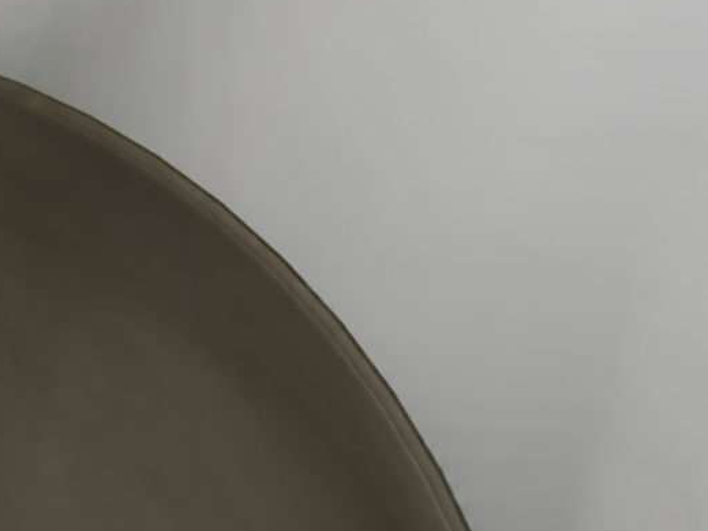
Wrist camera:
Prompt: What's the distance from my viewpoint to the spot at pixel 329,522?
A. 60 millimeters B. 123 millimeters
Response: B.

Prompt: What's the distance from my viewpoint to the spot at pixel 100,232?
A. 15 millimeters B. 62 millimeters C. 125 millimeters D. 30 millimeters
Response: C.

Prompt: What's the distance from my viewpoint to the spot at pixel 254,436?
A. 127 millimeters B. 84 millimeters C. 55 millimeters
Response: A.

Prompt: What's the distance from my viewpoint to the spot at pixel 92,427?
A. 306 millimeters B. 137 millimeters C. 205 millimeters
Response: B.

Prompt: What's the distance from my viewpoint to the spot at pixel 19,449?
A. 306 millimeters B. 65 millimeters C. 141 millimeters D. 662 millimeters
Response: C.

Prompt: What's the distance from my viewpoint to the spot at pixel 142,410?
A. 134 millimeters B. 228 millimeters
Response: A.

